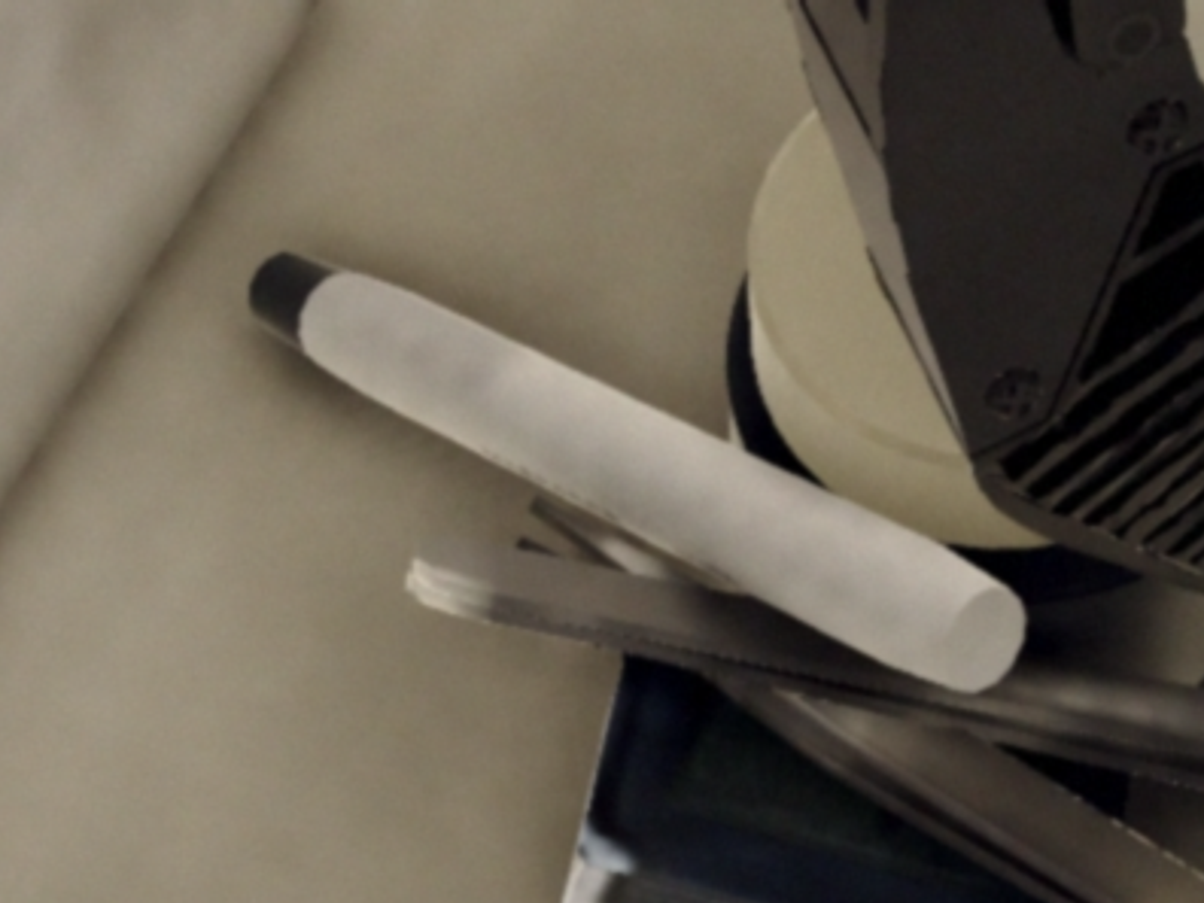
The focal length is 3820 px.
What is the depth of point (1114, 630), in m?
0.361
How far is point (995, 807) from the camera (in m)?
0.353
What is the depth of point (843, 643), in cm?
35.4
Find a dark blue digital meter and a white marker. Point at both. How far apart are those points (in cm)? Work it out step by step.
Dark blue digital meter: pixel (785, 843), depth ≈ 35.3 cm
White marker: pixel (755, 503), depth ≈ 34.8 cm
Gap in the image plane ≈ 3.1 cm
Depth gap = 35.3 - 34.8 = 0.5 cm
Distance = sqrt(gap in the image plane^2 + depth gap^2) = sqrt(3.1^2 + 0.5^2) = 3.1 cm
